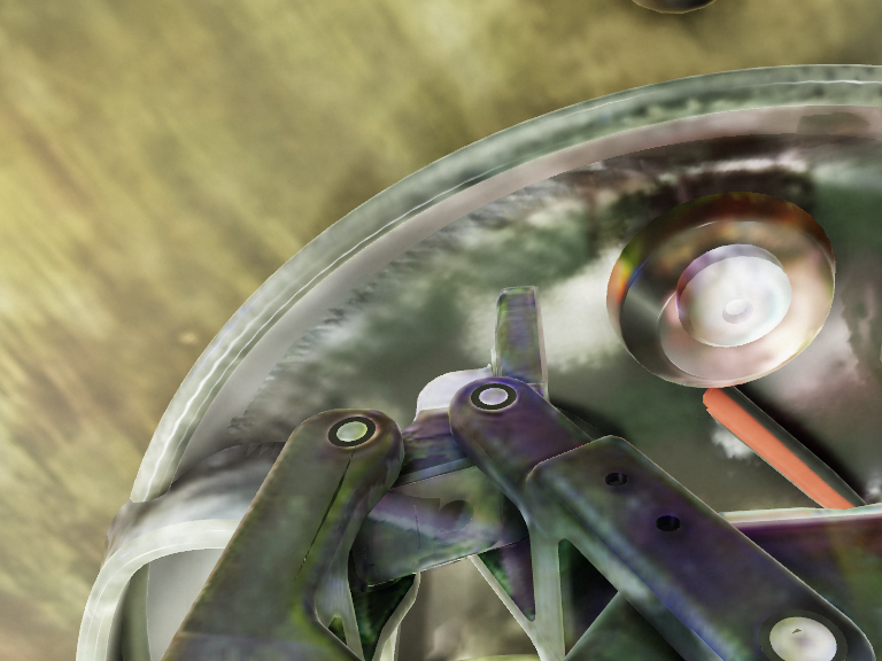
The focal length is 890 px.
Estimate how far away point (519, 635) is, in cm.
20.3
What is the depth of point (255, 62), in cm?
18.1
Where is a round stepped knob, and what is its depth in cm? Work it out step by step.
Position in the image: (699, 288)
Edges: (606, 289), (833, 289)
Size in pixels = 833 - 606 = 227 px
Real size ≈ 4.6 cm
Distance from the camera = focal length × real size / size in pixels = 890 × 4.6 / 227 = 18.0 cm
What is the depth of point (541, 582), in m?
0.105
